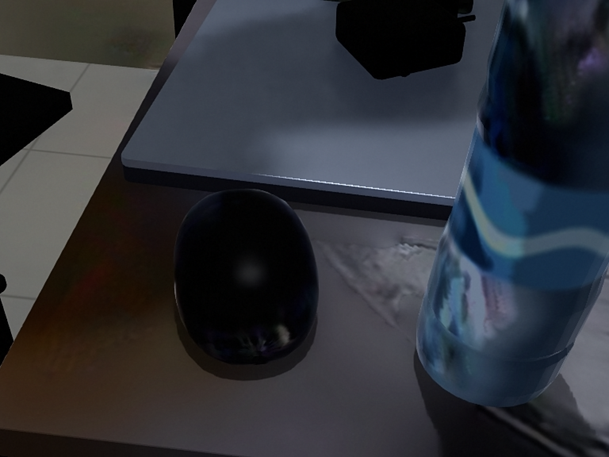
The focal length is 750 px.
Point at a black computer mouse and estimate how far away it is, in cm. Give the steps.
Pixel: (269, 305)
Edges: (173, 277), (318, 277)
Size in the image = 318 - 173 = 145 px
Real size ≈ 6.2 cm
Depth = focal length · real size / size in the image = 750 · 6.2 / 145 = 32.1 cm
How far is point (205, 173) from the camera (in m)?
0.39
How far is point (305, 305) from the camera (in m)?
0.31
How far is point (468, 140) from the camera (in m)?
0.42
